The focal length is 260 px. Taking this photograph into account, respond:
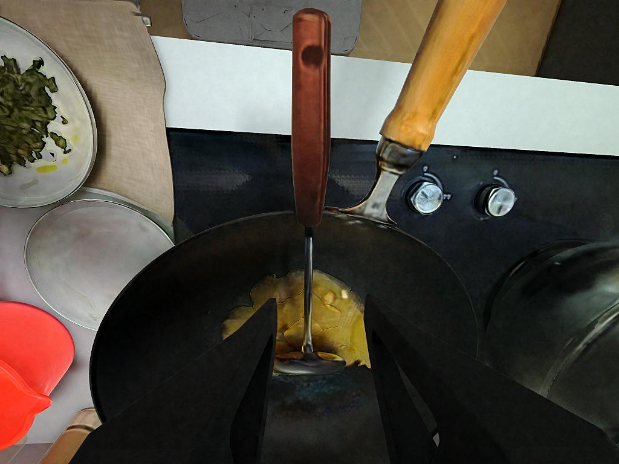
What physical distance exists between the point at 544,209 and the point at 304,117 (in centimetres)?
42.0

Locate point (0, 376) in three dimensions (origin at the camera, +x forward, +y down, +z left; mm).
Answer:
(376, 206, 442)

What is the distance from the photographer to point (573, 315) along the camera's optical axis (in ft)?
0.937

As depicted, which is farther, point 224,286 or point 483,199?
point 483,199

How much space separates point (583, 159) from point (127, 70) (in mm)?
579

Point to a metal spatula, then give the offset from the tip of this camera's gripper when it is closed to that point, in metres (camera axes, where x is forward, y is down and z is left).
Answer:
(315, 115), offset (0.017, -0.092, 0.002)

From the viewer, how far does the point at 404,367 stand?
7.0 cm

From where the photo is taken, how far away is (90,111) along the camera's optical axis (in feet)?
0.857

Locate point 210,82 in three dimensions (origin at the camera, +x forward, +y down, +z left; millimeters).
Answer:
(294, -168, 112)

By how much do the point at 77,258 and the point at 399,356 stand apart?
0.416 meters

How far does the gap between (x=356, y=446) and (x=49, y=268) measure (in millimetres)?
437

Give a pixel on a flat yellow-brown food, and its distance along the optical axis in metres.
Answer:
[321, 283], 0.305 metres

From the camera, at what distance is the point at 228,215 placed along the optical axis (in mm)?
340

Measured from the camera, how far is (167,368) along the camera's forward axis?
0.278 m

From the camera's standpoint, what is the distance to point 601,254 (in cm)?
32.5

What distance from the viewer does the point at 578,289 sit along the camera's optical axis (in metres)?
0.299

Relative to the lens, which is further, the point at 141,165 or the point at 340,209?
the point at 141,165

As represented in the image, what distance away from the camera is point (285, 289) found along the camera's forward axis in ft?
1.005

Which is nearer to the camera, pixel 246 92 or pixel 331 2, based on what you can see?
pixel 246 92
